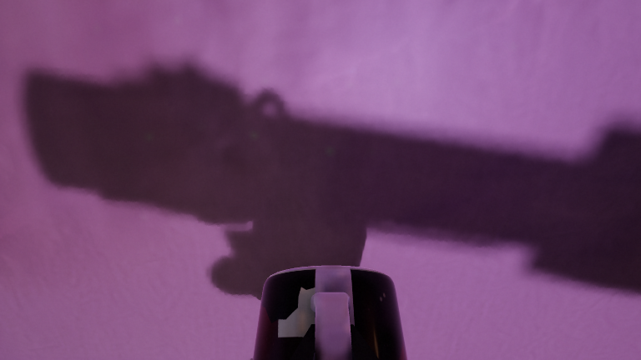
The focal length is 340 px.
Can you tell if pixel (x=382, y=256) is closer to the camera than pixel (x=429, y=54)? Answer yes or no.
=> No.
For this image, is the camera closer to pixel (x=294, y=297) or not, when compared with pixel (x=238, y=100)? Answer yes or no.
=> Yes.
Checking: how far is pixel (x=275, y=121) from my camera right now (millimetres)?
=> About 194 millimeters.
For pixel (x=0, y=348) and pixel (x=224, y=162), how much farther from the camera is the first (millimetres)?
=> About 79 millimeters.
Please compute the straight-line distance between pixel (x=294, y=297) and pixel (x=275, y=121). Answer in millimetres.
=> About 96 millimeters.
